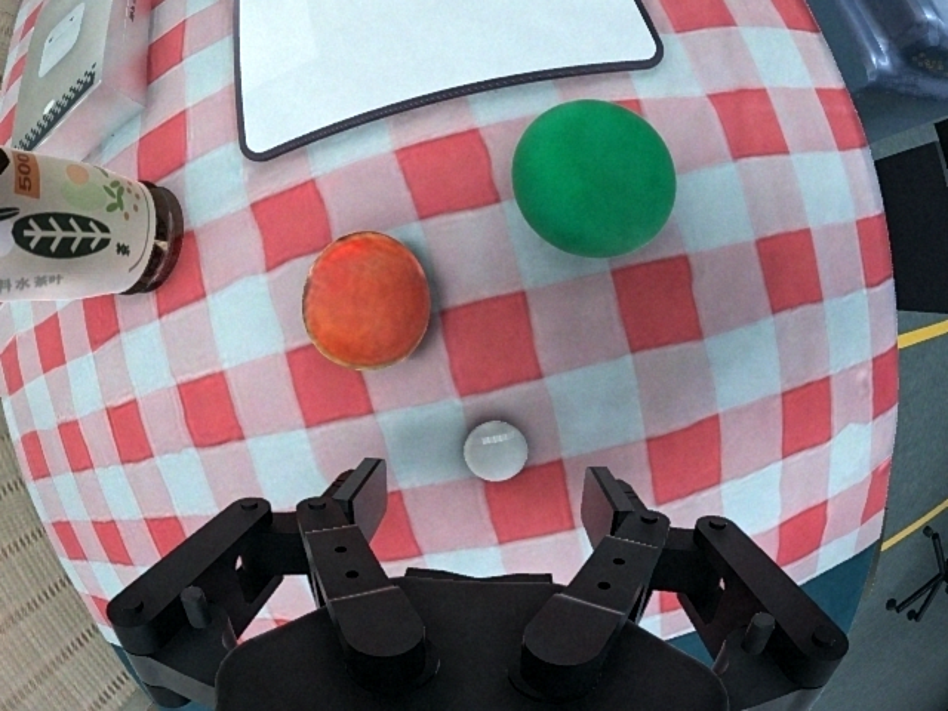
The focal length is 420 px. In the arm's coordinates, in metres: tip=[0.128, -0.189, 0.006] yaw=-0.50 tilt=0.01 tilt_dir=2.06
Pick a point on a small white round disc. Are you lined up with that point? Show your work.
Small white round disc: at (499, 452)
Spot straight below the gripper: (487, 450)
Gap right in the picture ≈ 0.005 m
Gap up in the picture ≈ -0.001 m
Picture right, in the arm's axes = (cos(yaw), sin(yaw)) = (cos(-0.50), sin(-0.50)) = (0.878, -0.479)
Picture up, in the arm's axes = (-sin(yaw), cos(yaw)) = (0.479, 0.878)
Move = gap right × picture right + gap up × picture up = 0.005 × (0.878, -0.479) + (-0.001) × (0.479, 0.878) = (0.004, -0.003) m
New position = tip + move = (0.128, -0.189) + (0.004, -0.003) = (0.132, -0.192) m
Distance to move = √(0.004² + (-0.003)²) = 0.005 m
Lined up (within 0.02 m)? 0.005 < 0.02, so yes
